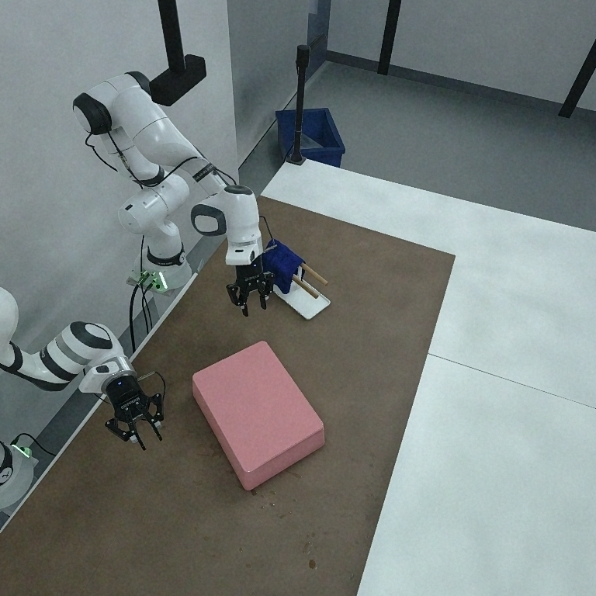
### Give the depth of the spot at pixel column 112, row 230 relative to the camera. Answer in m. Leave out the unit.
2.01

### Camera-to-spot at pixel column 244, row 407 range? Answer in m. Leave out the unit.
1.20

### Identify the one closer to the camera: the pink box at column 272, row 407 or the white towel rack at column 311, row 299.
pink box

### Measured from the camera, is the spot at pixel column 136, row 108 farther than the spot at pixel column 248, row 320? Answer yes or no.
No.

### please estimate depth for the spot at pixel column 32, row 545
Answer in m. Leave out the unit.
1.07

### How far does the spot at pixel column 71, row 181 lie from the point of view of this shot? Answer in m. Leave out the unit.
1.70

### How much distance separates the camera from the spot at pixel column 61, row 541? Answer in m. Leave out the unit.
1.08

